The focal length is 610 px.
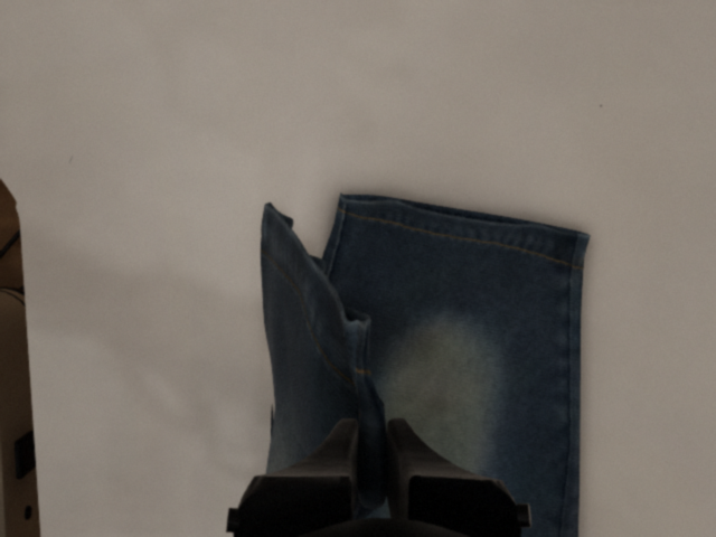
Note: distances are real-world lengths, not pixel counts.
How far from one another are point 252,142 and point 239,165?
1.8cm

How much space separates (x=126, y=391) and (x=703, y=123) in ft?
1.521

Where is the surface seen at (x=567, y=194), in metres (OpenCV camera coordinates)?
(0.155, -0.055, 0.448)

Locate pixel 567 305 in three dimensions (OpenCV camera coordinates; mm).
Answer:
(150, 27, 433)

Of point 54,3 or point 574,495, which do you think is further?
point 574,495

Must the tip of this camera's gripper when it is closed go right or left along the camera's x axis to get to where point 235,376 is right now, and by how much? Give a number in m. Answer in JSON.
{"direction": "left", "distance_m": 0.089}

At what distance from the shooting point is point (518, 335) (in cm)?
43.3

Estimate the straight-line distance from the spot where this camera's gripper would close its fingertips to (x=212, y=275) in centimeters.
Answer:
24.6

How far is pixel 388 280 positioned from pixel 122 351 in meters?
0.187

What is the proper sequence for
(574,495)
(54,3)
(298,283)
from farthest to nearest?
(574,495) > (54,3) > (298,283)

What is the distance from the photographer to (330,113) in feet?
1.391

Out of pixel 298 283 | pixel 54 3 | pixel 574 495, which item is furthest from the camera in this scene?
pixel 574 495

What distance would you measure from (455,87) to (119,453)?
1.133 feet

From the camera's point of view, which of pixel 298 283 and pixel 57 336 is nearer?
pixel 298 283

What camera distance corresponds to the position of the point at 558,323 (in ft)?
1.422

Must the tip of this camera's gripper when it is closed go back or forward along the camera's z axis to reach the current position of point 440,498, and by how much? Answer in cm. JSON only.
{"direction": "back", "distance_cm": 7.1}

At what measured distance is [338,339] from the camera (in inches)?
8.46

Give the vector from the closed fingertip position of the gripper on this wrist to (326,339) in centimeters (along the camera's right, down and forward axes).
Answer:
(-1.6, -3.4, 2.5)

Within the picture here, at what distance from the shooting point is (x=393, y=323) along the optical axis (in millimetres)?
426

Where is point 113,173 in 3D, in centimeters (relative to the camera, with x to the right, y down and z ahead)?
(-16.3, -6.3, 40.6)

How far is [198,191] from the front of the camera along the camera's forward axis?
0.414 meters

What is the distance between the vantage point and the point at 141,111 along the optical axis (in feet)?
1.337

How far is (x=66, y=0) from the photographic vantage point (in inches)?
15.74

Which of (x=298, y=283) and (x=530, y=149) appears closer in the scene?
(x=298, y=283)

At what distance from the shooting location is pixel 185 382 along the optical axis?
16.35 inches

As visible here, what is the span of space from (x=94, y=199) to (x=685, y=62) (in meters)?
0.440

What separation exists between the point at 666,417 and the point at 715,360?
0.059 m
